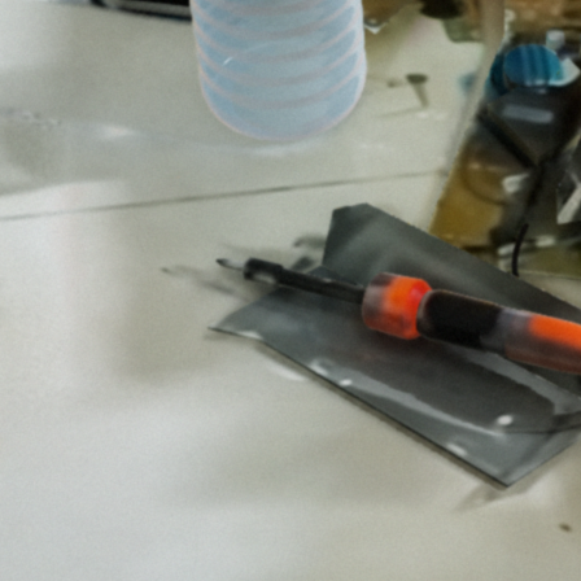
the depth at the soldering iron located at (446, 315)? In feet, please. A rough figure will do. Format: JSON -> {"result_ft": 4}
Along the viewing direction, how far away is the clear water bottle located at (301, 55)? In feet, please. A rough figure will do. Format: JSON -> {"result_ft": 4}
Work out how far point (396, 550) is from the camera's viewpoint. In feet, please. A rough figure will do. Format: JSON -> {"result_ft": 4}
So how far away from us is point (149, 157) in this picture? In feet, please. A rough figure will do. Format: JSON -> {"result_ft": 5}
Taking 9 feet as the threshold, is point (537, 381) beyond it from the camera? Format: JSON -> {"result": false}
